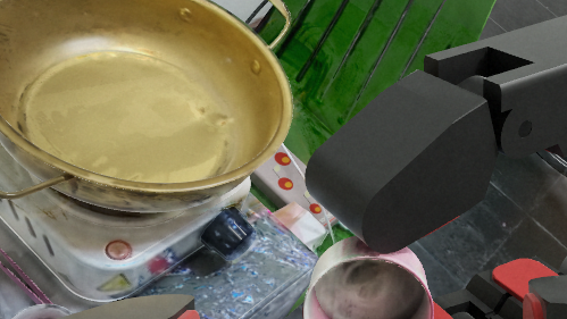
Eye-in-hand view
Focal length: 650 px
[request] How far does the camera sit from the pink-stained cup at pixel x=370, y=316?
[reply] 0.222 m
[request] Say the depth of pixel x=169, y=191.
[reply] 0.372 m
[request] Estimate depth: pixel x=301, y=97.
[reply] 0.932 m
